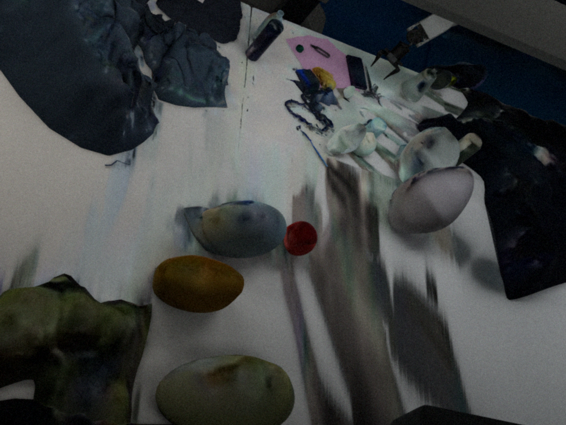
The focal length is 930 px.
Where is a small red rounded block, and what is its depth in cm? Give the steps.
Location: (301, 236)
Opposite edges: (295, 255), (305, 221)
Size in the image = √((305 - 295)² + (255 - 221)²) = 35 px
True size ≈ 12.8 cm
Distance from the camera = focal length × true size / size in the image = 930 × 12.8 / 35 = 340.1 cm
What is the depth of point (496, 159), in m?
4.24
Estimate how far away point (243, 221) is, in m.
3.17
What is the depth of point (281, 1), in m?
4.56
